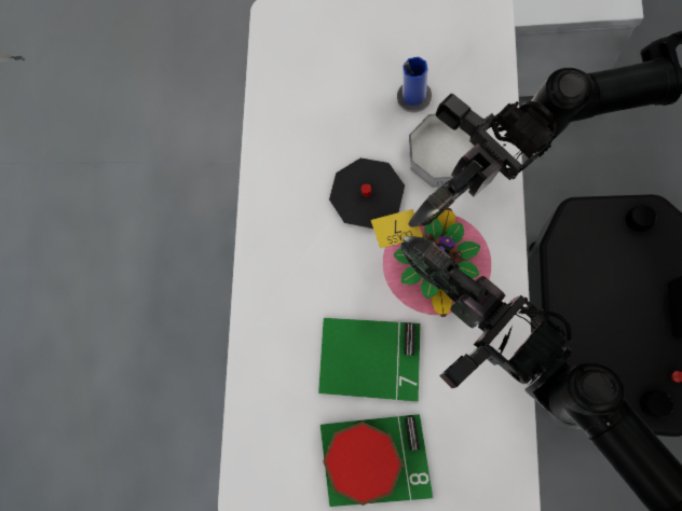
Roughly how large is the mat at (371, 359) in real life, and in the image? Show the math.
True size ≈ 19.5 cm
Edges: (320, 356), (419, 362)
Size in the image = √((419 − 320)² + (362 − 356)²) = 99 px
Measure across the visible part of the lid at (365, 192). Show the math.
True size ≈ 14.9 cm
Edges: (336, 211), (396, 174)
Size in the image = √((396 − 336)² + (211 − 174)²) = 70 px
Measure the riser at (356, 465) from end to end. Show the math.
True size ≈ 13.4 cm
Edges: (329, 476), (396, 450)
Size in the image = √((396 − 329)² + (476 − 450)²) = 72 px
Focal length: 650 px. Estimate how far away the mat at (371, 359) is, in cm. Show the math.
Depth = focal length × true size / size in the image = 650 × 19.5 / 99 = 128.0 cm
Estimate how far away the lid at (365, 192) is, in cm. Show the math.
Depth = focal length × true size / size in the image = 650 × 14.9 / 70 = 138.4 cm
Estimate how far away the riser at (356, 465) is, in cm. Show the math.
Depth = focal length × true size / size in the image = 650 × 13.4 / 72 = 121.0 cm
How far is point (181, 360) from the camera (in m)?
2.194
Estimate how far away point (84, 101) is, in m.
2.549
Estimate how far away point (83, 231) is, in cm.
240.1
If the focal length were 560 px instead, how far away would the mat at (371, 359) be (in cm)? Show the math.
Depth = focal length × true size / size in the image = 560 × 19.5 / 99 = 110.3 cm
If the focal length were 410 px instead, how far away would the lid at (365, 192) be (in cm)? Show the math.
Depth = focal length × true size / size in the image = 410 × 14.9 / 70 = 87.3 cm
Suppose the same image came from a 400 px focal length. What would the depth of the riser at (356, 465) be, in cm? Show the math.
Depth = focal length × true size / size in the image = 400 × 13.4 / 72 = 74.4 cm
